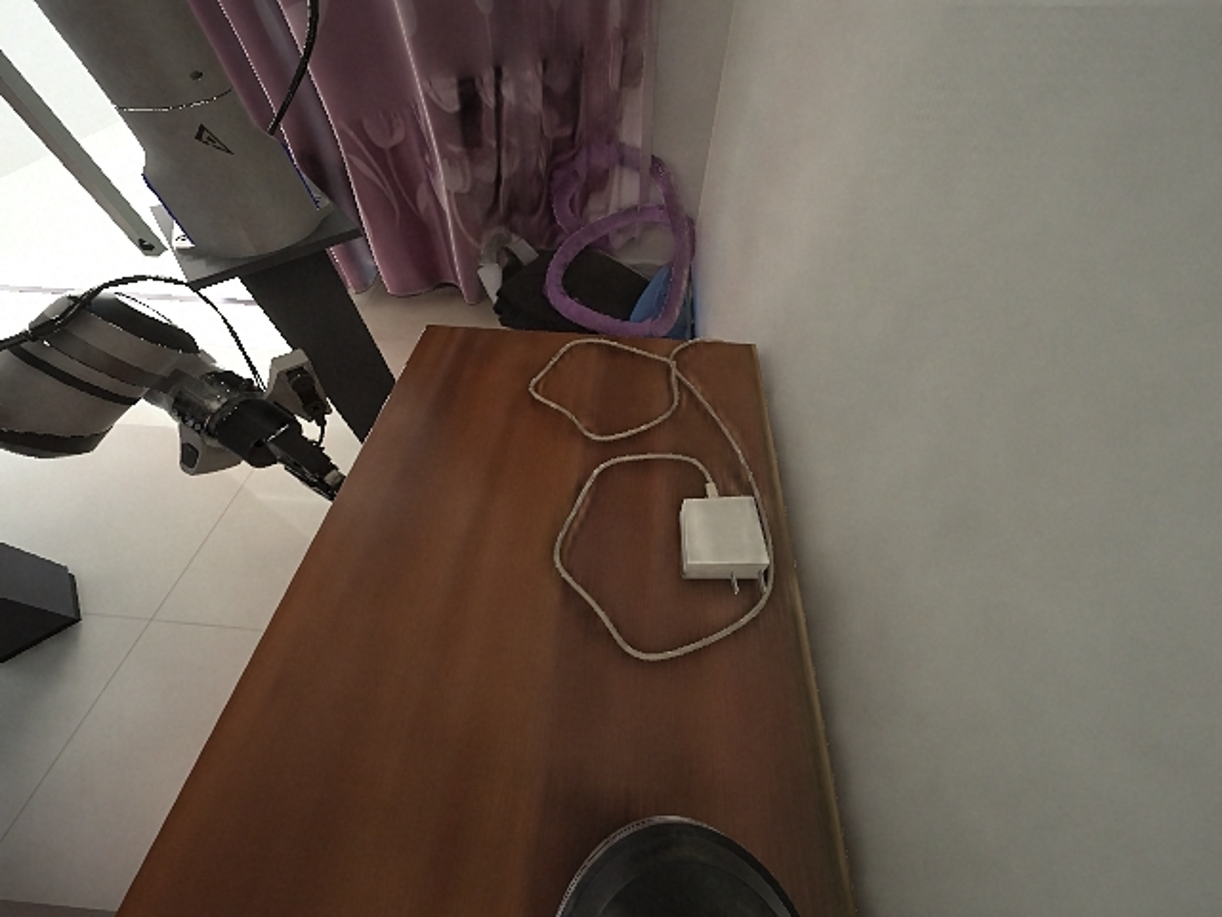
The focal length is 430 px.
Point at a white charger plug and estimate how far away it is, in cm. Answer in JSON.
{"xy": [726, 547], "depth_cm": 30.9}
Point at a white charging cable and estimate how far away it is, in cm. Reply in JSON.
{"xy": [682, 650], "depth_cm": 28.7}
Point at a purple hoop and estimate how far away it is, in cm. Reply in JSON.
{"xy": [682, 266], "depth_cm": 99.9}
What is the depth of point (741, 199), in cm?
63.7
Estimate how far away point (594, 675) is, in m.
0.28
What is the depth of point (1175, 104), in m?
0.12
